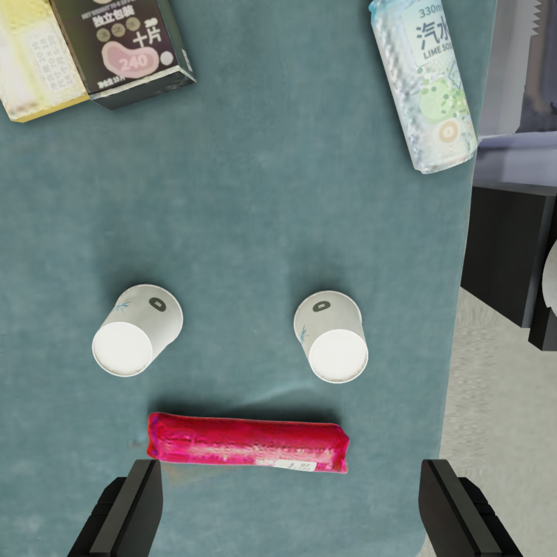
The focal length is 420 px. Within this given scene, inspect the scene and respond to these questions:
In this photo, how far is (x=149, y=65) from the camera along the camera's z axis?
0.340 m

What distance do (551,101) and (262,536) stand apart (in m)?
0.636

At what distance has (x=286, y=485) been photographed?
50.6 centimetres

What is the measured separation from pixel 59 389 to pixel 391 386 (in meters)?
0.369

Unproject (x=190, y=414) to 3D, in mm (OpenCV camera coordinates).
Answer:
(-99, 153, 479)

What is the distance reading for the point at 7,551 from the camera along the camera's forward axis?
1.737 feet

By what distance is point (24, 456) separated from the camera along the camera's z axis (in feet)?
1.615

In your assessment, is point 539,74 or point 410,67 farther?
point 539,74

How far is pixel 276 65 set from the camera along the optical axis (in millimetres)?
383

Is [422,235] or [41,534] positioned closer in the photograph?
[422,235]

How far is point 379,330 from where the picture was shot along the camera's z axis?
1.488 feet

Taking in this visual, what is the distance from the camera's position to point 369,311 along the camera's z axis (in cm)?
44.8

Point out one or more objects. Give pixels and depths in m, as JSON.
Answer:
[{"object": "red snack packet", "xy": [264, 446], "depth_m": 0.440}, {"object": "white paper cup", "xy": [344, 338], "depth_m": 0.372}]

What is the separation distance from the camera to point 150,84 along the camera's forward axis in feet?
1.155

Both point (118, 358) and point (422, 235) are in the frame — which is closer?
point (118, 358)

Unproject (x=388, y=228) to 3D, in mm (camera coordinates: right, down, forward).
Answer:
(110, -50, 424)

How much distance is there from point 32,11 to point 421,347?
1.570 feet

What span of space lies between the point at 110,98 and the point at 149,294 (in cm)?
17.9
